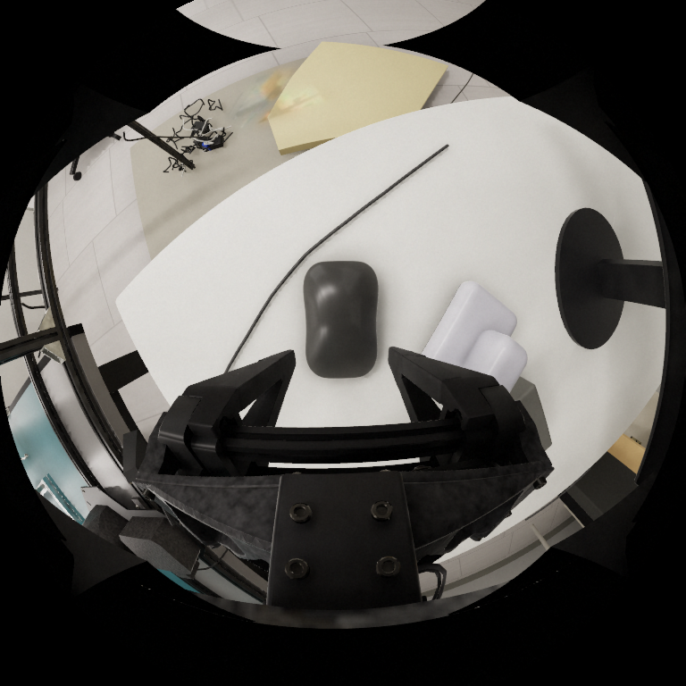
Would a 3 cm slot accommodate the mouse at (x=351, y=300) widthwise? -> No.
